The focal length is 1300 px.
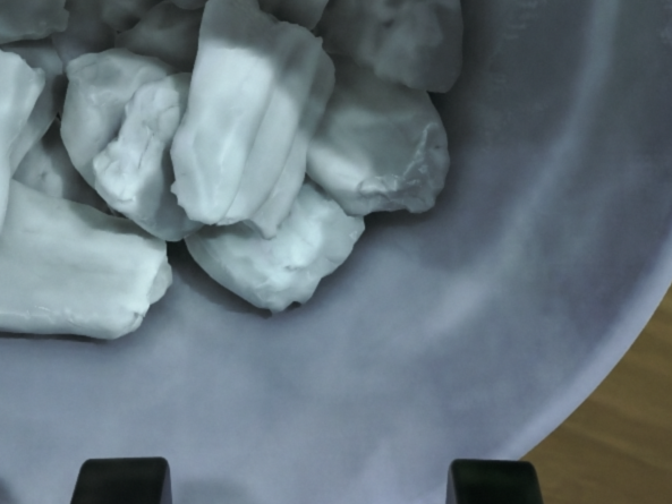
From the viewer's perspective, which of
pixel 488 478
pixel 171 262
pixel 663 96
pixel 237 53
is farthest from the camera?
pixel 171 262

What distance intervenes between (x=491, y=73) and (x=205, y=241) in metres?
0.046

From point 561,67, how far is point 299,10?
0.037 metres

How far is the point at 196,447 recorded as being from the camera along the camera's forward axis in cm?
17.2

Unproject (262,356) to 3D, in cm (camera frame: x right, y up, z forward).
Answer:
(-1.0, -1.5, 18.2)

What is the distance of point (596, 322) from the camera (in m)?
0.144

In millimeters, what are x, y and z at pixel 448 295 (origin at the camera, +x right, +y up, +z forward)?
(15, -6, 170)

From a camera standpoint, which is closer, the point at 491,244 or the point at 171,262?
the point at 491,244

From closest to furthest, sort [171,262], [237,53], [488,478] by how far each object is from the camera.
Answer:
[488,478] < [237,53] < [171,262]

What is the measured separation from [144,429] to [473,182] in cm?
5.6

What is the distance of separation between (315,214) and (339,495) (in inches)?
1.54

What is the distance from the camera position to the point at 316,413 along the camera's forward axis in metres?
0.171

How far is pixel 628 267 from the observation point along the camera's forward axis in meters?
0.140

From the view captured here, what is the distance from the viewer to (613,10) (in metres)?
0.141

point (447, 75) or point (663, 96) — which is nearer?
point (663, 96)

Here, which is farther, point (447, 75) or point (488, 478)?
point (447, 75)

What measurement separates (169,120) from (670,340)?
0.148 meters

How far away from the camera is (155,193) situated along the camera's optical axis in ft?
0.566

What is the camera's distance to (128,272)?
18.2cm

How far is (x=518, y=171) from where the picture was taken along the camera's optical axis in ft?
0.544

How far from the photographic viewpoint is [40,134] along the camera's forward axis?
0.603 ft

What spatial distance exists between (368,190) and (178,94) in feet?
0.092

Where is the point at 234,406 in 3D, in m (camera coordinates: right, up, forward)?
(-0.014, -0.021, 0.177)
